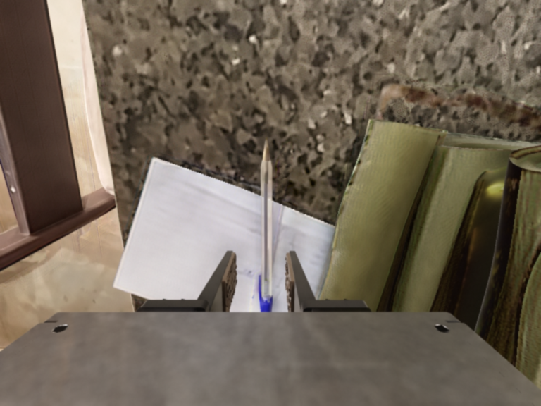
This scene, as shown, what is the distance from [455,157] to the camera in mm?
165

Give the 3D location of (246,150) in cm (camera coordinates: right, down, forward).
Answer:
(-1.7, -3.8, 20.3)

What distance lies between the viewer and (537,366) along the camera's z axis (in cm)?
13.8

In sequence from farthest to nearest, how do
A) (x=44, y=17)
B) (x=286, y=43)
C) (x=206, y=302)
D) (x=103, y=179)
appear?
(x=103, y=179)
(x=44, y=17)
(x=286, y=43)
(x=206, y=302)

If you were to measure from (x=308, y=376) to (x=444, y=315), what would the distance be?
6.0cm

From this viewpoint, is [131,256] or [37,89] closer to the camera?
[131,256]

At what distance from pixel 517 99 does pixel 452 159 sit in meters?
0.076

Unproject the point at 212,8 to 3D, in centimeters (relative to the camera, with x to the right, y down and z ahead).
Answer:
(-3.6, -11.9, 17.3)

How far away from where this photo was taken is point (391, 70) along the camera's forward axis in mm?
184

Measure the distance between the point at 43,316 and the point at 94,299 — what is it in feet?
0.832

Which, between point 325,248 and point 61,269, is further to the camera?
point 61,269

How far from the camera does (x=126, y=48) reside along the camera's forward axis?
18.1 cm

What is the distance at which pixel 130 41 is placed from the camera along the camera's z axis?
180 millimetres

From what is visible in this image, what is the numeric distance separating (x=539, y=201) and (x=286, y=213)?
0.141 m

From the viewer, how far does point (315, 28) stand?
176 mm

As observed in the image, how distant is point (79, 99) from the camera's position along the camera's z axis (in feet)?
2.915

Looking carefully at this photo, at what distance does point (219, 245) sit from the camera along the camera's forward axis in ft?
0.745

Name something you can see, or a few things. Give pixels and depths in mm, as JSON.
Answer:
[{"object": "ballpoint pen", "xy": [265, 227], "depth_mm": 212}]
